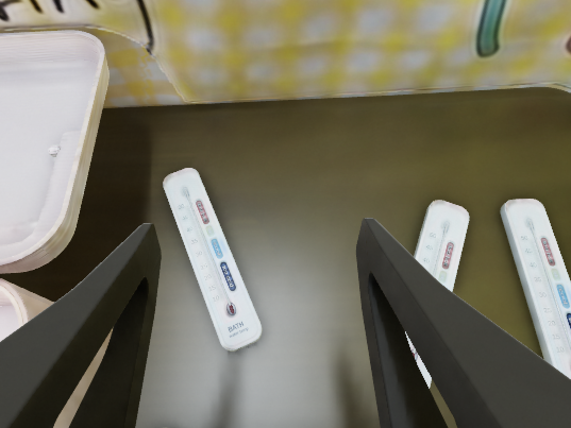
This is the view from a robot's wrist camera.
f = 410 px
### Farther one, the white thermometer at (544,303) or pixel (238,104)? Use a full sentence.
From the camera's viewpoint, the farther of the white thermometer at (544,303) and pixel (238,104) is pixel (238,104).

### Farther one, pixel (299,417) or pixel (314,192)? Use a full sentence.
From the camera's viewpoint, the farther of pixel (299,417) and pixel (314,192) is pixel (314,192).

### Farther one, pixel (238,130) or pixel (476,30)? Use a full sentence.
From the camera's viewpoint, the farther of pixel (238,130) and pixel (476,30) is pixel (238,130).

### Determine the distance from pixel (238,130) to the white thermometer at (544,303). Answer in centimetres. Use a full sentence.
A straight line from pixel (238,130) to the white thermometer at (544,303) would be 26.1cm long.

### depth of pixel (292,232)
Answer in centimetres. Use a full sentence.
In camera coordinates, pixel (292,232) has a depth of 31.5cm.

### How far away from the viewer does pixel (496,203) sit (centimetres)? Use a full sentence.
From the lens, pixel (496,203) is about 32.8cm away.

